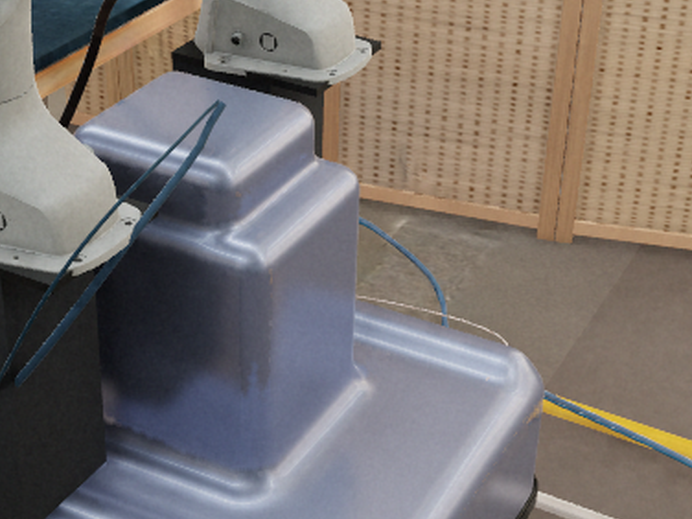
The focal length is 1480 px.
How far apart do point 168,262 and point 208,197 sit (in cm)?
9.0

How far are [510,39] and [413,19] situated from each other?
7.46 inches

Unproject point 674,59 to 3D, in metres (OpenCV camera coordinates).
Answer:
(0.604, -0.367, 2.683)

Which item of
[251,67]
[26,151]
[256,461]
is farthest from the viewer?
[251,67]

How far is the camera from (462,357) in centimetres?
189.3

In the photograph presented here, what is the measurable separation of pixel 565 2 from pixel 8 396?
1514 millimetres

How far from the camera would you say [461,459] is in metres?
1.74

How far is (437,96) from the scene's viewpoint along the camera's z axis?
2.85 m

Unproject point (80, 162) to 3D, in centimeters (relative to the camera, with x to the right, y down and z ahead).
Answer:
(-25.2, -9.2, 141.5)

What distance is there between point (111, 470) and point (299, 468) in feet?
0.70

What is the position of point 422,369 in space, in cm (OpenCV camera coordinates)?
(9.8, 14.0, 188.8)

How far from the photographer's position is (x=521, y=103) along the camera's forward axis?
280.0 centimetres

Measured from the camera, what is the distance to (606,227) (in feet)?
9.44

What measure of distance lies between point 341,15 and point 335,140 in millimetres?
1158

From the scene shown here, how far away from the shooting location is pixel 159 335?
64.20 inches

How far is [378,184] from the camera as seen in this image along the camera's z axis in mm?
2982

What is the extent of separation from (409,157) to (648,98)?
1.614 ft

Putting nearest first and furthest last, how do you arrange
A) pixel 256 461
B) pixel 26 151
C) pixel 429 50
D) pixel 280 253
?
1. pixel 26 151
2. pixel 280 253
3. pixel 256 461
4. pixel 429 50

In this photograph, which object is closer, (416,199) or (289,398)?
(289,398)

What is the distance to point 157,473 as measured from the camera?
5.556 ft

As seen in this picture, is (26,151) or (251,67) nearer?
(26,151)

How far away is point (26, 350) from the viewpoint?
1.48 m

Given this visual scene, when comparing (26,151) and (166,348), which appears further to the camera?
(166,348)
